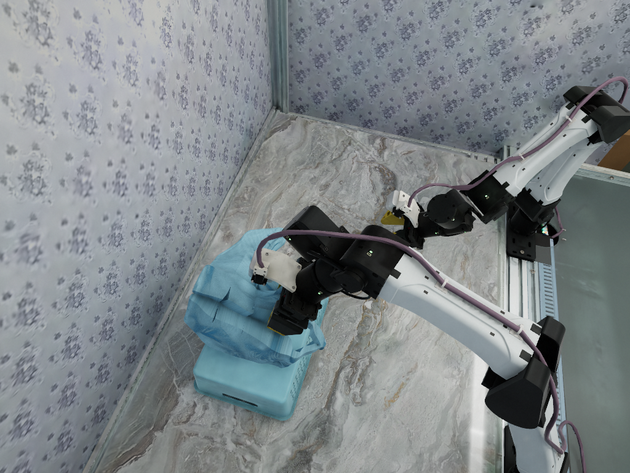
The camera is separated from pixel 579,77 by 107.1 centimetres.
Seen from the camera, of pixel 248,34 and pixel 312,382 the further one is pixel 248,34.
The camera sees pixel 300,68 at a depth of 126.8 centimetres.
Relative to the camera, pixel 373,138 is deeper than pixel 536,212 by 30.8 centimetres.
